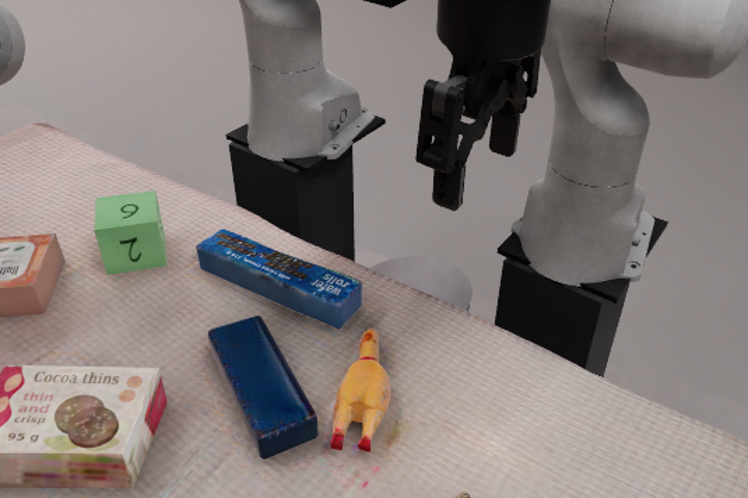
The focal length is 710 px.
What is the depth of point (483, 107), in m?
0.49
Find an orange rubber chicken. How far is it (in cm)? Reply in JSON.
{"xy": [369, 390], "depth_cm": 70.0}
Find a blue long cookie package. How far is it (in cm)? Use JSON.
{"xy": [306, 288], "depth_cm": 81.5}
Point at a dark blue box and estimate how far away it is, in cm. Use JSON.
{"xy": [256, 374], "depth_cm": 71.4}
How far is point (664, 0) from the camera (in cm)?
70.1
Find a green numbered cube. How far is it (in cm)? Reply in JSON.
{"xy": [115, 228], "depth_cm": 83.9}
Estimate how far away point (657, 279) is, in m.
2.08
